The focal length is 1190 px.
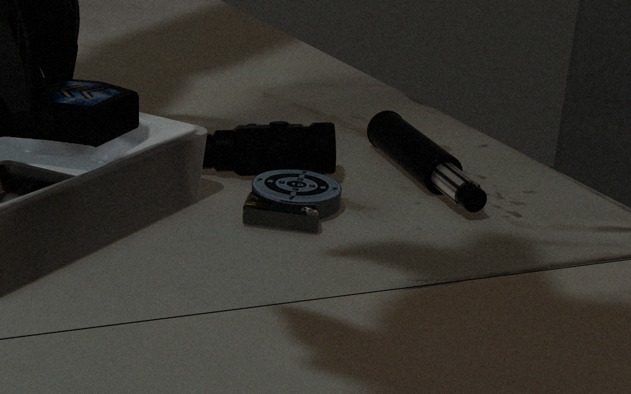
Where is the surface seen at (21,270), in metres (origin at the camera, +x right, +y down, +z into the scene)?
(-0.118, 0.029, 0.476)

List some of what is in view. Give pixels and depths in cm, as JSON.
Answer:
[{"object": "black silver silencer", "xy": [420, 149], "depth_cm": 63.0}]

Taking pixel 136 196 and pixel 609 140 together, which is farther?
pixel 609 140

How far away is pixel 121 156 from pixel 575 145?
0.347 meters

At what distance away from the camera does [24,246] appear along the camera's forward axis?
1.552 ft

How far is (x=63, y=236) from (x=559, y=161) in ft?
1.284

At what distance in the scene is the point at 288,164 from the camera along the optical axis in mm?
615

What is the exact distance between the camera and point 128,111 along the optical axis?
0.566 metres

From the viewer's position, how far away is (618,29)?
72.2cm

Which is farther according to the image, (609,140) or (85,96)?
(609,140)

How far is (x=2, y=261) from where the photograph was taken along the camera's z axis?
0.464 m

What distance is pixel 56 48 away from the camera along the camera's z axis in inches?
22.83

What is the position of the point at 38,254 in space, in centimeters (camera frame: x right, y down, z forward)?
(-11.3, 2.4, 48.3)

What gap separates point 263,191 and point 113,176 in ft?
0.278

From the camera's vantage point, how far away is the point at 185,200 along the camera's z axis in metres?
0.575

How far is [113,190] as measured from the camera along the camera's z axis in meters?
0.518

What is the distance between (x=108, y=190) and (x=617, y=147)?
1.166 ft

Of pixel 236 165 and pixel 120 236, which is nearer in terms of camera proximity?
pixel 120 236
